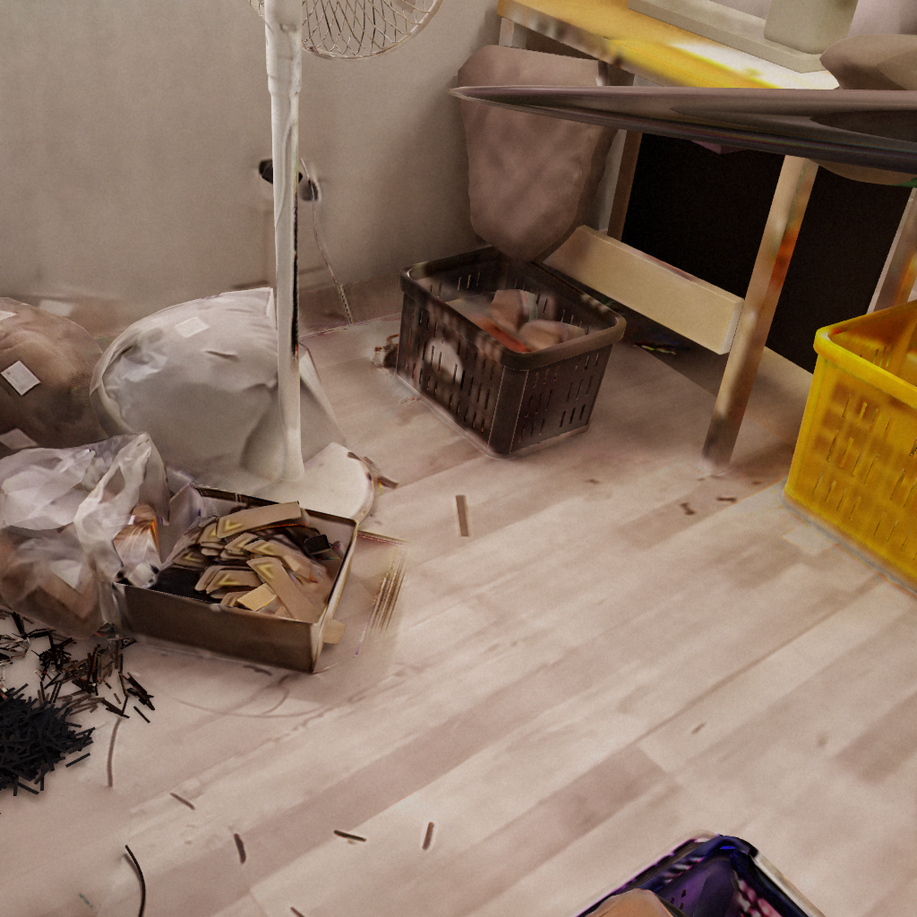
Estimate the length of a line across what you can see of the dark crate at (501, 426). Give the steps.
True size ≈ 46.6 cm
Opposite edges: (401, 317), (598, 390)
Size in the image = √((598 - 401)² + (390 - 317)²) = 210 px
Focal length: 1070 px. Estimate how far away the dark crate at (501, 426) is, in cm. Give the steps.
Depth = focal length × true size / size in the image = 1070 × 46.6 / 210 = 237.4 cm
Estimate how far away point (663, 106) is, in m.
1.001
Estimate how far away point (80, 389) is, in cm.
198.4
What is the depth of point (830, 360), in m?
2.013
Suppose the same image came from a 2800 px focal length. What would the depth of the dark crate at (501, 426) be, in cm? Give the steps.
Depth = focal length × true size / size in the image = 2800 × 46.6 / 210 = 621.3 cm
